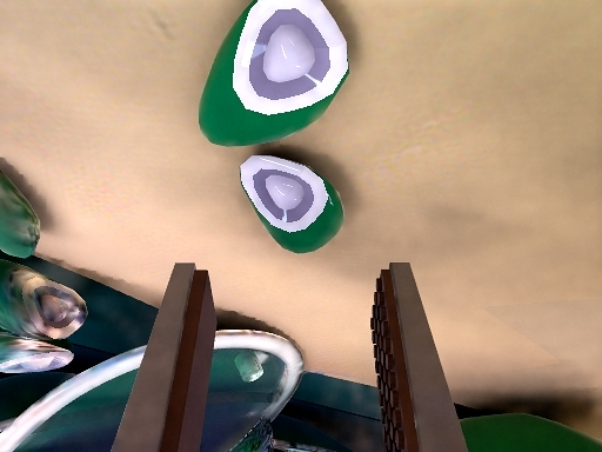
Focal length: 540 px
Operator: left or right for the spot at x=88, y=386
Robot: Left
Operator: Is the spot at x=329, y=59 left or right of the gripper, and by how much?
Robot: Right by 0.3 in
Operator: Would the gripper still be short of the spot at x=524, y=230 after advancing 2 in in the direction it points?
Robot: No
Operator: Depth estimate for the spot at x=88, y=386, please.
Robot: 7.1 in
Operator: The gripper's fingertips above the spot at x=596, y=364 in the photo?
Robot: Yes
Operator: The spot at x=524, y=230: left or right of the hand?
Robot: Right
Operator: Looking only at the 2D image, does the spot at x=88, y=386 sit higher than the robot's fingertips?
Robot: No
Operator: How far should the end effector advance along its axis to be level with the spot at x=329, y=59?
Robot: 0.2 in
